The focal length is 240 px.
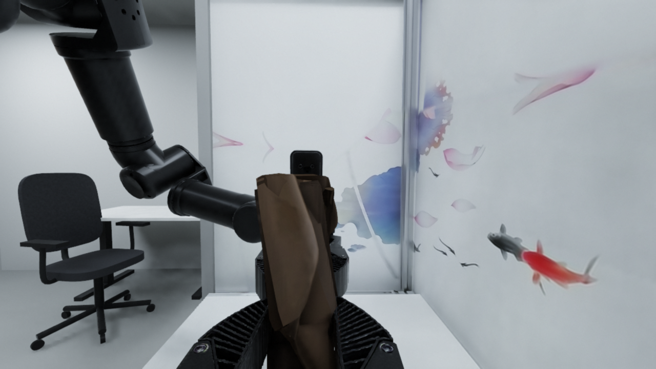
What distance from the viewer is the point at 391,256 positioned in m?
0.89

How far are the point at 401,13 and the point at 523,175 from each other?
0.74m

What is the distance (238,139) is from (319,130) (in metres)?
0.29

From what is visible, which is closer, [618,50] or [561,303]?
[618,50]

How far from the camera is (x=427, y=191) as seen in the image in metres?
0.76

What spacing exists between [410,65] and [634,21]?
614 mm

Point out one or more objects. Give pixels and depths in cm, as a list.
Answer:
- brown cloth [299, 229]: 12.9 cm

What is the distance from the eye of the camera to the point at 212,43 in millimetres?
833

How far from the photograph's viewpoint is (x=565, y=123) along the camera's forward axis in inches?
13.11

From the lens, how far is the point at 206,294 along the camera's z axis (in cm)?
86.1

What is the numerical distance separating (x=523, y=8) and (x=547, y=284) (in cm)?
44.6

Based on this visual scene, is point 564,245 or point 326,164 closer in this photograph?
point 564,245

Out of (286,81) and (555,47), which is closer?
(555,47)

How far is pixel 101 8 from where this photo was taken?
333 millimetres

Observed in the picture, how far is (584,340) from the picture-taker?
313mm

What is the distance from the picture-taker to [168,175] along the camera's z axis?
19.57 inches

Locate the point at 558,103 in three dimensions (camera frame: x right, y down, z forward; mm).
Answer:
(325, -114, 342)

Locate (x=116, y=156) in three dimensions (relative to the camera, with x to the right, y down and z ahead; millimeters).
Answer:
(-407, -54, 466)
